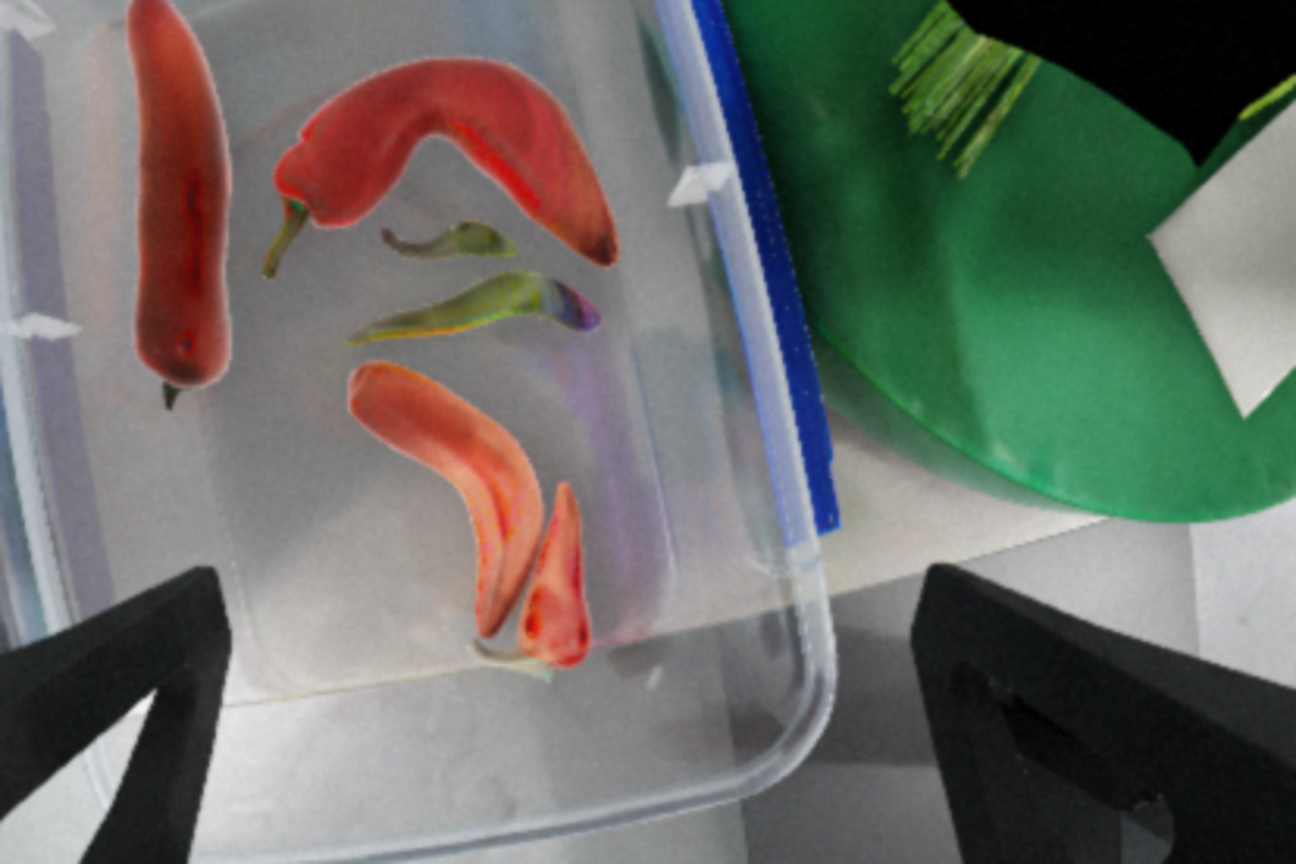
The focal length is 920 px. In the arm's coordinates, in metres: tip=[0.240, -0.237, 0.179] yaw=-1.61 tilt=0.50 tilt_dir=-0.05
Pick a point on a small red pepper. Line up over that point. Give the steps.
Small red pepper: at (546, 643)
Going straight down, the gripper lands at: (547, 502)
Offset right in the picture ≈ -0.001 m
Offset up in the picture ≈ -0.050 m
Picture right, in the arm's axes = (cos(yaw), sin(yaw)) = (cos(-1.61), sin(-1.61)) = (-0.039, -0.999)
Picture up, in the arm's axes = (-sin(yaw), cos(yaw)) = (0.999, -0.039)
Move = offset right × picture right + offset up × picture up = -0.001 × (-0.039, -0.999) + (-0.050) × (0.999, -0.039) = (-0.050, 0.003) m
Goal = tip + move = (0.240, -0.237) + (-0.050, 0.003) = (0.190, -0.234) m
Length of the move = √((-0.050)² + 0.003²) = 0.050 m
Lined up before the move (within 0.02 m)? 0.050 ≥ 0.02, so no
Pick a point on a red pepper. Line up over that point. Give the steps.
Red pepper: at (468, 439)
Going straight down, the gripper lands at: (547, 502)
Offset right in the picture ≈ -0.029 m
Offset up in the picture ≈ 0.024 m
Picture right, in the arm's axes = (cos(yaw), sin(yaw)) = (cos(-1.61), sin(-1.61)) = (-0.039, -0.999)
Picture up, in the arm's axes = (-sin(yaw), cos(yaw)) = (0.999, -0.039)
Move = offset right × picture right + offset up × picture up = -0.029 × (-0.039, -0.999) + 0.024 × (0.999, -0.039) = (0.025, 0.028) m
Goal = tip + move = (0.240, -0.237) + (0.025, 0.028) = (0.265, -0.209) m
Length of the move = √(0.025² + 0.028²) = 0.038 m
Lined up before the move (within 0.02 m)? 0.038 ≥ 0.02, so no
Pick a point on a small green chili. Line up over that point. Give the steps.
Small green chili: at (489, 239)
Going straight down, the gripper lands at: (547, 502)
Offset right in the picture ≈ -0.023 m
Offset up in the picture ≈ 0.101 m
Picture right, in the arm's axes = (cos(yaw), sin(yaw)) = (cos(-1.61), sin(-1.61)) = (-0.039, -0.999)
Picture up, in the arm's axes = (-sin(yaw), cos(yaw)) = (0.999, -0.039)
Move = offset right × picture right + offset up × picture up = -0.023 × (-0.039, -0.999) + 0.101 × (0.999, -0.039) = (0.102, 0.019) m
Goal = tip + move = (0.240, -0.237) + (0.102, 0.019) = (0.342, -0.218) m
Length of the move = √(0.102² + 0.019²) = 0.104 m
Lined up before the move (within 0.02 m)? 0.104 ≥ 0.02, so no
